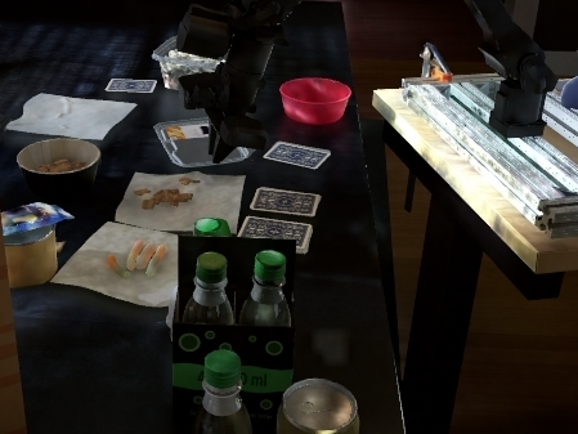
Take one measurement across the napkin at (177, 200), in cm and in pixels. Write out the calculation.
True size ≈ 16.3 cm
Edge pixels: (123, 199), (240, 203)
Size in pixels = sqrt((240 - 123)^2 + (203 - 199)^2) = 117 px
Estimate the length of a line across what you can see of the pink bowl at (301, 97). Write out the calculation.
True size ≈ 10.6 cm
Edge pixels: (283, 101), (347, 101)
Size in pixels = 347 - 283 = 64 px
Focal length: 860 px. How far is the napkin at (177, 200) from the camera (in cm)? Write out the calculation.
Depth = focal length * true size / size in pixels = 860 * 16.3 / 117 = 119.8 cm
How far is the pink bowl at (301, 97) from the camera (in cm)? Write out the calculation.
Depth = focal length * true size / size in pixels = 860 * 10.6 / 64 = 142.4 cm
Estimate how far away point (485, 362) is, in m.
2.034
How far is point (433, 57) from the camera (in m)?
1.557
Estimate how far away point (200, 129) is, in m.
1.406
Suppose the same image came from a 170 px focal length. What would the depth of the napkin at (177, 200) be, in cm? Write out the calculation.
Depth = focal length * true size / size in pixels = 170 * 16.3 / 117 = 23.7 cm
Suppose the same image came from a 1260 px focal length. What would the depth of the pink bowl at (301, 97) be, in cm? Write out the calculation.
Depth = focal length * true size / size in pixels = 1260 * 10.6 / 64 = 208.7 cm
